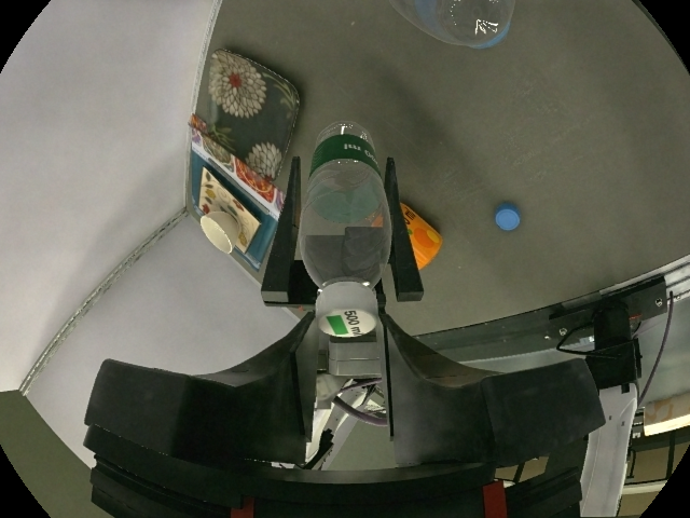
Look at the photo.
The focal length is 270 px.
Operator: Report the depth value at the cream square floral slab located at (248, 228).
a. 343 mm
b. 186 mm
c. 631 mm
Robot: c.
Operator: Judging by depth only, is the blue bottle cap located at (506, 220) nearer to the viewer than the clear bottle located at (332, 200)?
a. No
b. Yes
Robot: a.
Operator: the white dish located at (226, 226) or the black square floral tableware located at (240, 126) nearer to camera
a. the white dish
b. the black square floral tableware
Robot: b.
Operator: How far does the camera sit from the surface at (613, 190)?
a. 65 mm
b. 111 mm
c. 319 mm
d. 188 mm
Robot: d.
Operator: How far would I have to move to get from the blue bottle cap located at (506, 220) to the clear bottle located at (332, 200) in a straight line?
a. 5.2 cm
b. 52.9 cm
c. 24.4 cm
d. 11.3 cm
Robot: c.
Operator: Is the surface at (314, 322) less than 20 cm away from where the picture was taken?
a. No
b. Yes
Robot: b.
